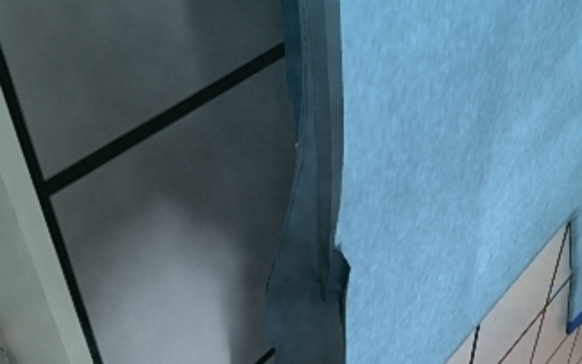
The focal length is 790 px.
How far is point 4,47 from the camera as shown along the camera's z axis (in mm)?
129

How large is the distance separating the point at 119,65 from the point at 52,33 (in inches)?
0.63

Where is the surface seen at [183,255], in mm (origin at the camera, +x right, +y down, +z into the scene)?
(-25, 17, 186)

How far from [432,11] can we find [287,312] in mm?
115

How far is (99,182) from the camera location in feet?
0.512

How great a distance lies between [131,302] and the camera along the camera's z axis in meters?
0.179

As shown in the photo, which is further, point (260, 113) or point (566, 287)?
point (566, 287)

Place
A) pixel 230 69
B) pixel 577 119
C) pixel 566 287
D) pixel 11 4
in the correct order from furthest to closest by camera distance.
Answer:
pixel 566 287 → pixel 577 119 → pixel 230 69 → pixel 11 4

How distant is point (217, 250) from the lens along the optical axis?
196 millimetres

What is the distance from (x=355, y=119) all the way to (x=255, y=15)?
0.049 meters

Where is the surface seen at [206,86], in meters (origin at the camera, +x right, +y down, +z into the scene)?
(-0.017, -0.020, 0.168)

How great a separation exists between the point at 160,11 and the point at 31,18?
2.7 cm

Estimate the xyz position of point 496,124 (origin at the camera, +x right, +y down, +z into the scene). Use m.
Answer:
(0.076, -0.021, 0.288)

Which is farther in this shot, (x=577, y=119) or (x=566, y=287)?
(x=566, y=287)

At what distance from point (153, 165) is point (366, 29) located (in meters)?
0.064

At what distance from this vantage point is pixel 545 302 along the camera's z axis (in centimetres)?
49.7

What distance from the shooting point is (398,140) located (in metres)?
0.232

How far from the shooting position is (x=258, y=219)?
0.204 metres

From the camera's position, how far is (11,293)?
168 mm

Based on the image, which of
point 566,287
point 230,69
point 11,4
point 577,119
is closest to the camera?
point 11,4

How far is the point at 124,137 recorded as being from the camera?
0.512ft

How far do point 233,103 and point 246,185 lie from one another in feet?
0.082
